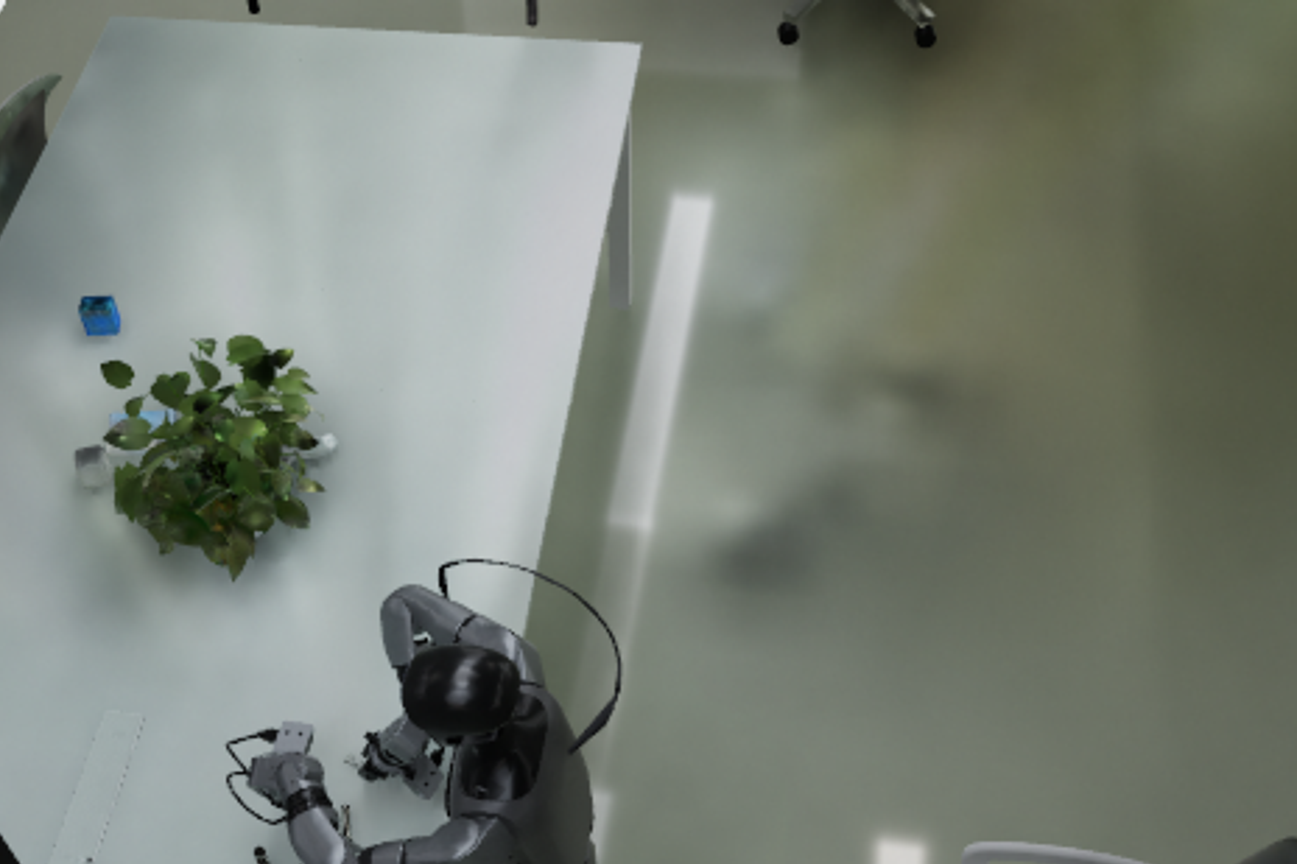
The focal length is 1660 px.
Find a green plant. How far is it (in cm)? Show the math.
Pixel: (216, 518)
Edges: (149, 534), (308, 374)
Apparent size = sqrt((308 - 149)**2 + (534 - 374)**2) = 226 px
Actual size ~ 37.3 cm
Distance from the camera = focal length * actual size / apparent size = 1660 * 37.3 / 226 = 274.0 cm
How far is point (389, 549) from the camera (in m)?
2.762
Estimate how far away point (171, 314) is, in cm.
313.6
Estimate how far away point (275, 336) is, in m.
3.078
